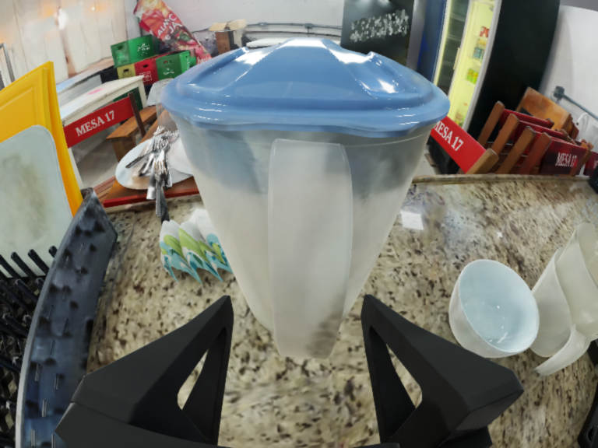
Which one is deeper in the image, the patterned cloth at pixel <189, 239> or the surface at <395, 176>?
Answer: patterned cloth at pixel <189, 239>
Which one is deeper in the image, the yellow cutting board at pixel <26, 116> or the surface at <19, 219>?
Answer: surface at <19, 219>
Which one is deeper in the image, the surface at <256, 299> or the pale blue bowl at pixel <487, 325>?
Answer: pale blue bowl at pixel <487, 325>
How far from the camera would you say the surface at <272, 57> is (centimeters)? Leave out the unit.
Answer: 9.4
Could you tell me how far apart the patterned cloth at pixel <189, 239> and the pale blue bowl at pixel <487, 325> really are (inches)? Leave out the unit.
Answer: 16.2
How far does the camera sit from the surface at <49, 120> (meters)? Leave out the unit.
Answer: 0.210
